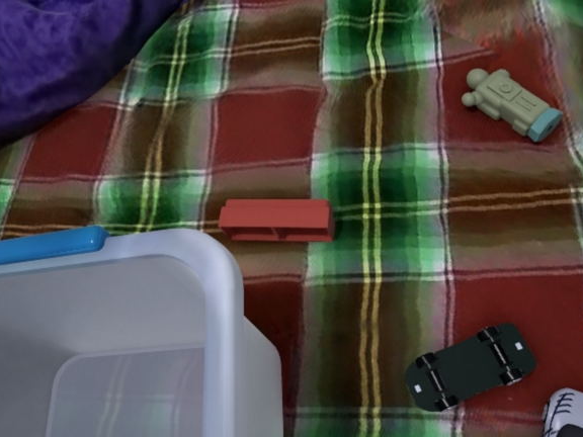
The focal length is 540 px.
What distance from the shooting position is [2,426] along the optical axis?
11.19 inches

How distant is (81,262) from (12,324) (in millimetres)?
98

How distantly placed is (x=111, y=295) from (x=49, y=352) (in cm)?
11.0

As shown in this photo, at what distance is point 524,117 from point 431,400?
0.17 metres

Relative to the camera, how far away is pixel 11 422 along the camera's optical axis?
29.1cm

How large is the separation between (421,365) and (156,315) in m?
0.13

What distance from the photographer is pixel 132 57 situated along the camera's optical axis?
0.43 m

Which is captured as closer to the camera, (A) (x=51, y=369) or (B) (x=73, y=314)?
(B) (x=73, y=314)

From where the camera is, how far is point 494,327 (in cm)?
26.9

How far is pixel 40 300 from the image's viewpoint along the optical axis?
0.24 metres

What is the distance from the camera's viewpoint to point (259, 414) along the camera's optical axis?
0.24 metres

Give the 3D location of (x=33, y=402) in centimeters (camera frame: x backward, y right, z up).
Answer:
(-30.9, -14.9, -10.6)

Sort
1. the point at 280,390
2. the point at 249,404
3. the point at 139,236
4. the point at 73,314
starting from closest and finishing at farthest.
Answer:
the point at 139,236
the point at 249,404
the point at 73,314
the point at 280,390

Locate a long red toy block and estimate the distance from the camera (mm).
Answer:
(289, 220), 312 mm

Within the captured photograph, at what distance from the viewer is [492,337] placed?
27.1cm

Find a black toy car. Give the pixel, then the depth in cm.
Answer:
[448, 371], 26.6 cm

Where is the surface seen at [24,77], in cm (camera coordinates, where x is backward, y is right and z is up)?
(-40.1, -20.1, 10.6)

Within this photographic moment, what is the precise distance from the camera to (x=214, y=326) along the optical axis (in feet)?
0.59

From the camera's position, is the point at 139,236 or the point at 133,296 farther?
the point at 133,296
